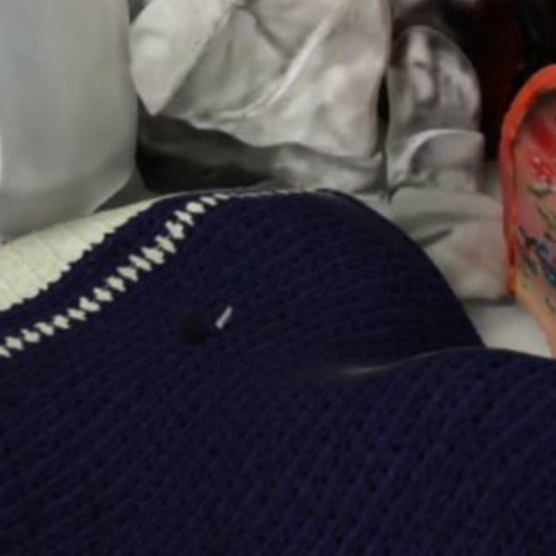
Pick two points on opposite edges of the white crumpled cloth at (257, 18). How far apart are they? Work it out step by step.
True size: about 13.7 cm
Endpoints: (127, 2), (390, 35)
Size in pixels = sqrt((390 - 127)^2 + (35 - 2)^2) = 265 px
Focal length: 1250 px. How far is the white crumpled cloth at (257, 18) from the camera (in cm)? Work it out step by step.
Depth = focal length * true size / size in pixels = 1250 * 13.7 / 265 = 64.6 cm
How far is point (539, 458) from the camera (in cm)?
47.3
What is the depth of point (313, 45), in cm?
63.7
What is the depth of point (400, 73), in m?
0.706
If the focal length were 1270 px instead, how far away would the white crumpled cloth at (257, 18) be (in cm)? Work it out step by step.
Depth = focal length * true size / size in pixels = 1270 * 13.7 / 265 = 65.7 cm
